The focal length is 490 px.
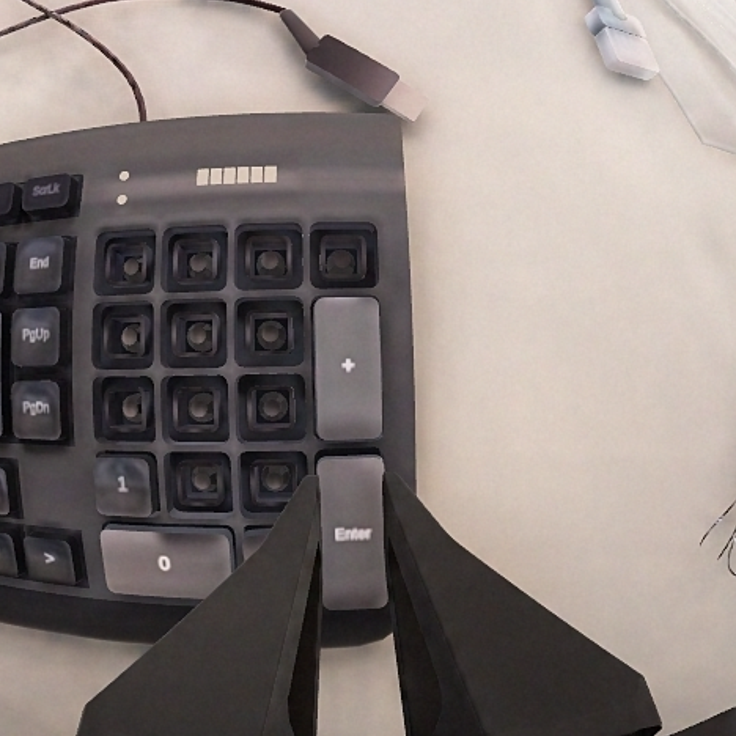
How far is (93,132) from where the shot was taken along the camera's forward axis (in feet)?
0.370

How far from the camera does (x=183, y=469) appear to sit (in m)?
0.119

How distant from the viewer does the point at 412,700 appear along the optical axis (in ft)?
0.261

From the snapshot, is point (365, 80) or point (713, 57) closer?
point (365, 80)

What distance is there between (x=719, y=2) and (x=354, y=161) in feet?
0.858

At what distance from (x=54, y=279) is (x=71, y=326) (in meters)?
0.013

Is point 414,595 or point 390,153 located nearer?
point 414,595

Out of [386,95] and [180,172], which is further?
[386,95]

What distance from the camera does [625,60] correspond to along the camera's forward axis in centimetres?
15.2

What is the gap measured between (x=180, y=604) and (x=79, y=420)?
5.5 centimetres

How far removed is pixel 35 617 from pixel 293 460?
0.094 meters

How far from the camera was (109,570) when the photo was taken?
10.8 centimetres

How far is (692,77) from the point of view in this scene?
16.4cm

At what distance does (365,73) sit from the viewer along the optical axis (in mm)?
138

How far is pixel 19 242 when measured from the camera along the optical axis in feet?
0.347

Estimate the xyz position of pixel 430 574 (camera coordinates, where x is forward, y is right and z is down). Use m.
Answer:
(0.065, 0.009, 0.029)

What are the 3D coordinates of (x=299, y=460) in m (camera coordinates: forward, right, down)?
(0.125, -0.018, 0.024)

